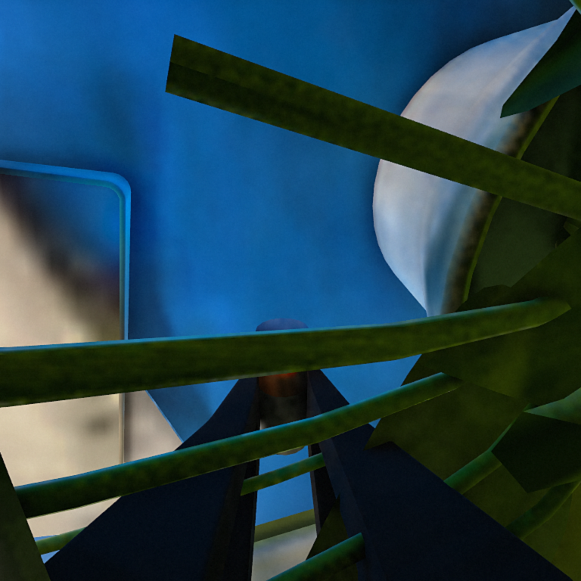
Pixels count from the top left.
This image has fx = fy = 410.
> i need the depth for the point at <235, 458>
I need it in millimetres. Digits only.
38
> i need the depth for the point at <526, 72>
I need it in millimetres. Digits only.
94
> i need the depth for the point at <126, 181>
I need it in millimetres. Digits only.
165
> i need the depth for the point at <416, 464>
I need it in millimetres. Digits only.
62
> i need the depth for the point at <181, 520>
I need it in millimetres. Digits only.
50
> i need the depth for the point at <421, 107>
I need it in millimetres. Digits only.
169
